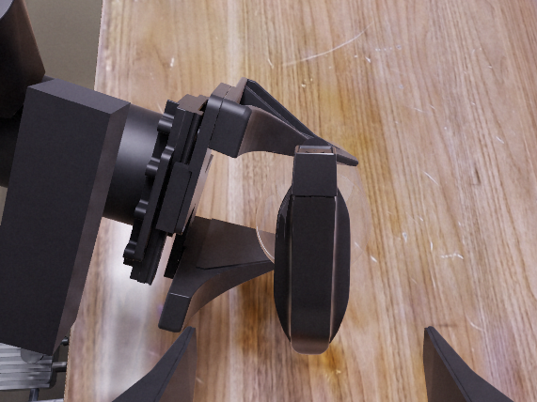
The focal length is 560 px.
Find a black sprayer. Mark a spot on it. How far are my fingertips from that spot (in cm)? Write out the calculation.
Where the fingertips would meet: at (310, 343), depth ≈ 18.2 cm
Black sprayer: at (319, 215), depth ≈ 19.4 cm
Ahead = object depth − fingertip depth = 19.4 − 18.2 = 1.2 cm
Right of the fingertips ≈ 0.3 cm
Down from the fingertips ≈ -4.2 cm
Total distance = √(ahead² + right² + down²) = √(1.2² + 0.3² + (-4.2)²) = 4.4 cm
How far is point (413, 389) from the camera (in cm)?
41.7
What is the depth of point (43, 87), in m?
0.172
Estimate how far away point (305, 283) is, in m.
0.202
